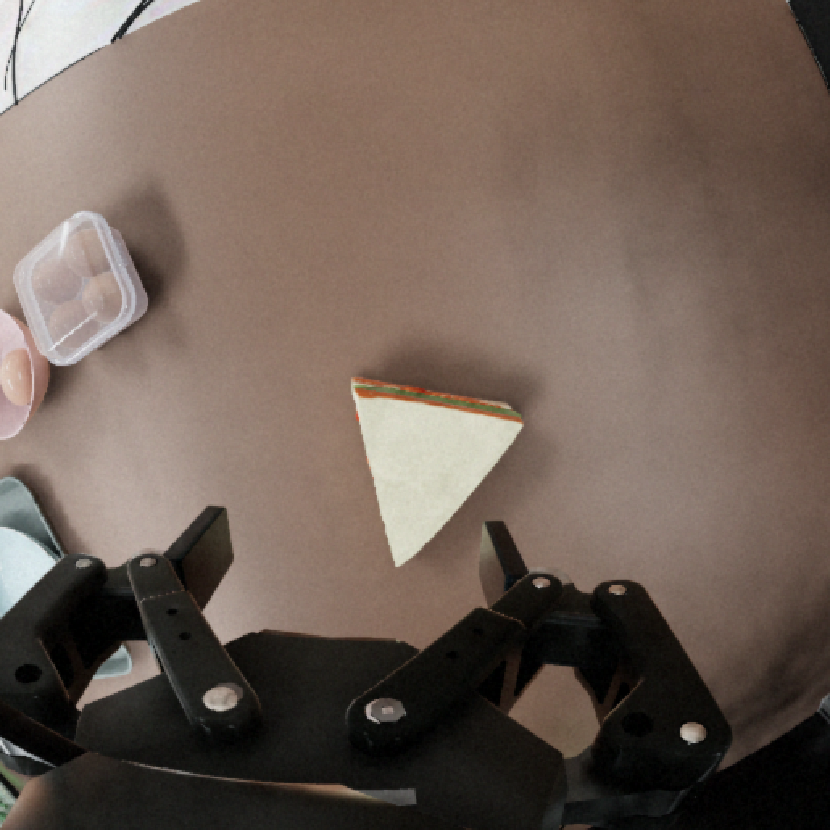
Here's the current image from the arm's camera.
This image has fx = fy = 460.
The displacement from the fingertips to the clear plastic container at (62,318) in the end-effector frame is 23.1 cm left, 8.1 cm up and 12.9 cm forward.
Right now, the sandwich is 15.2 cm from the gripper tips.
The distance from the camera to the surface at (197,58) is 31.5 cm.
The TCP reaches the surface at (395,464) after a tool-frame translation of 1.4 cm right, 2.4 cm down and 14.7 cm forward.
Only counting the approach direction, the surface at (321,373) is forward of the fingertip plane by 19.6 cm.
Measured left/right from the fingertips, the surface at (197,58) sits 16.0 cm left.
